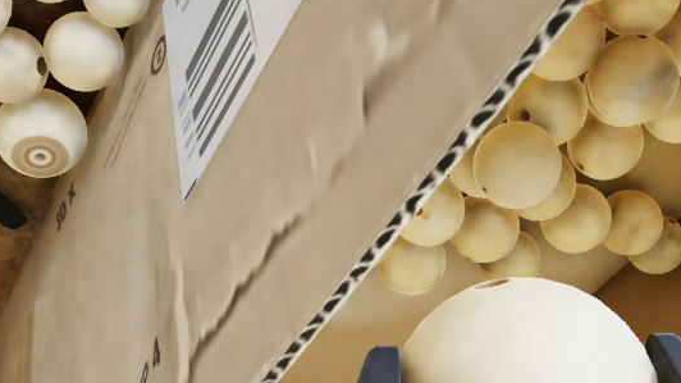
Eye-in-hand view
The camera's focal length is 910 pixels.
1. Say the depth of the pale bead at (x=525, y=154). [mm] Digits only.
300
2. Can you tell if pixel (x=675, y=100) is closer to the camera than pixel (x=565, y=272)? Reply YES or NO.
YES
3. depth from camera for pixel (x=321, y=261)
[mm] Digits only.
150
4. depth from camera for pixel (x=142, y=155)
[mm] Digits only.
251
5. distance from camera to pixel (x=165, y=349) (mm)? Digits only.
197
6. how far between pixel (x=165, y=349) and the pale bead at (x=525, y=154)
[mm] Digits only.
150
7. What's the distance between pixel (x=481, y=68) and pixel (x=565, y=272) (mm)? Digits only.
320
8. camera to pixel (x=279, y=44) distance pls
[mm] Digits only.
189
